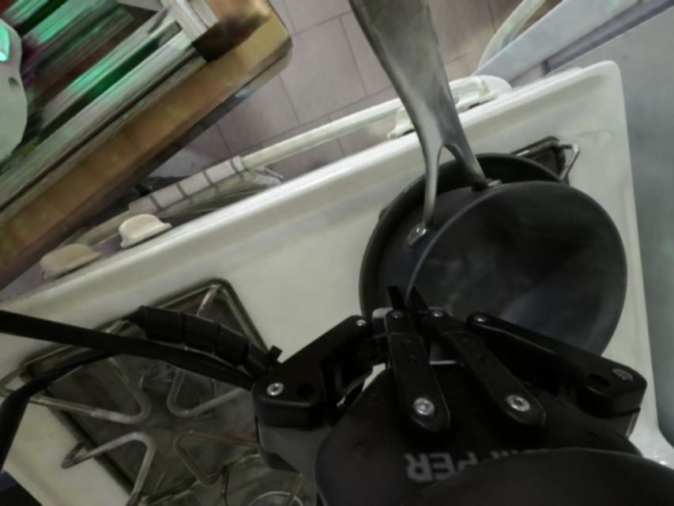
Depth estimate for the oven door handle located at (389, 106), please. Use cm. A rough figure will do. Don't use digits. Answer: Thirty-eight centimetres
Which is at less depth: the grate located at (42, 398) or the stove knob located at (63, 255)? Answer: The grate
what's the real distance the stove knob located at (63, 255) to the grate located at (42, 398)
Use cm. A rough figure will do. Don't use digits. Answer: Fifteen centimetres
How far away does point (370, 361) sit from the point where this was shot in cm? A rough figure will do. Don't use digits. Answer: Twelve centimetres
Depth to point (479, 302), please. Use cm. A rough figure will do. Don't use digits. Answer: Twenty-five centimetres
